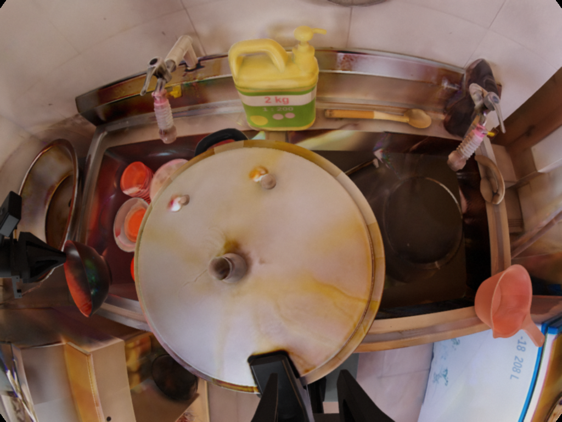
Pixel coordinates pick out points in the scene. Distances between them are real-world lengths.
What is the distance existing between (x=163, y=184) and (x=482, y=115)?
0.521 m

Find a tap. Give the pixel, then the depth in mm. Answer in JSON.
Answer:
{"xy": [475, 140], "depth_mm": 314}

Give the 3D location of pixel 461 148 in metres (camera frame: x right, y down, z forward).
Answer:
(0.337, -0.116, 0.345)

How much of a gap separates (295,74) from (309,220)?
26.1 centimetres

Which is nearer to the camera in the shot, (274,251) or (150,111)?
(274,251)

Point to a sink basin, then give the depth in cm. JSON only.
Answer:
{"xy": [479, 271], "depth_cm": 44.1}

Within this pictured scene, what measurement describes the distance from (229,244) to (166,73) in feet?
1.041

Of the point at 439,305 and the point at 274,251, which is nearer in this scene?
the point at 274,251

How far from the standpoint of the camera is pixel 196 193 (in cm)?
25.5

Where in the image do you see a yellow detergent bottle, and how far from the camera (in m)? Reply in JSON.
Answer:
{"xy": [276, 99], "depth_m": 0.402}

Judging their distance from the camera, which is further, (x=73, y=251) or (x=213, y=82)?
(x=213, y=82)

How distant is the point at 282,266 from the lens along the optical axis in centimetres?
22.5

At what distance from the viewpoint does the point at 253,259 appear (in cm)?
22.7

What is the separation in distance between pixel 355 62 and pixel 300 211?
1.251 ft

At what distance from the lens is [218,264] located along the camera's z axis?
18.5 cm

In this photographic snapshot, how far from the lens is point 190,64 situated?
423 millimetres

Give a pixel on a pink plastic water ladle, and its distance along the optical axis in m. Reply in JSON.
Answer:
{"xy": [498, 305], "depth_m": 0.373}

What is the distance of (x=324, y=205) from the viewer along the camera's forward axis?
0.792 ft

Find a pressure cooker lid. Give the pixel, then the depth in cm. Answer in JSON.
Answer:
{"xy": [288, 210], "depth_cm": 23.9}

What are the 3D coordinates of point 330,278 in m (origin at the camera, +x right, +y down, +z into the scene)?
(0.048, 0.066, 0.222)

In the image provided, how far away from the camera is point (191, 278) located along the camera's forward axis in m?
0.230

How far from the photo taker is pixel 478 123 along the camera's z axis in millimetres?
299
